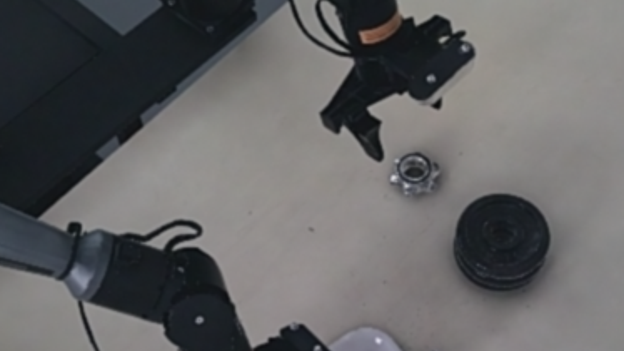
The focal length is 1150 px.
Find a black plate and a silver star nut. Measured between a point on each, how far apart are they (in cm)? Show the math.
Black plate: at (496, 261), depth ~ 113.8 cm
Silver star nut: at (429, 169), depth ~ 123.5 cm
Offset across the image ~ 10.1 cm
Depth offset = 123.5 - 113.8 = 9.7 cm
Total distance = sqrt(offset across the image**2 + depth offset**2) = sqrt(10.1**2 + 9.7**2) = 14.0 cm
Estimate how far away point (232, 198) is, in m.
1.252
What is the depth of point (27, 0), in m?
1.432
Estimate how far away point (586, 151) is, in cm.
125.7
